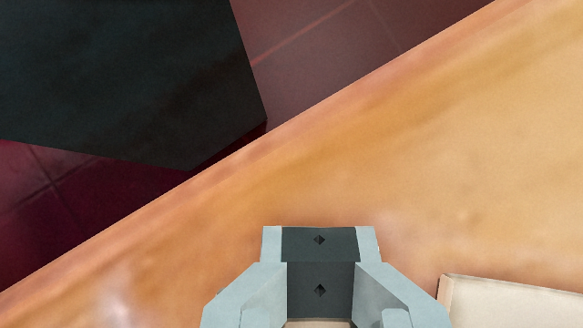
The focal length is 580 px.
Prompt: Please report the distance between the lens and the spot at (388, 322).
Response: About 12 cm.

Prompt: Please report the distance between the lens and the spot at (168, 24).
Response: About 30 cm.

Prompt: Please report the distance between the lens and the spot at (286, 32).
Response: About 87 cm.

Prompt: Please report the distance between the lens and the spot at (258, 72).
Response: About 87 cm.

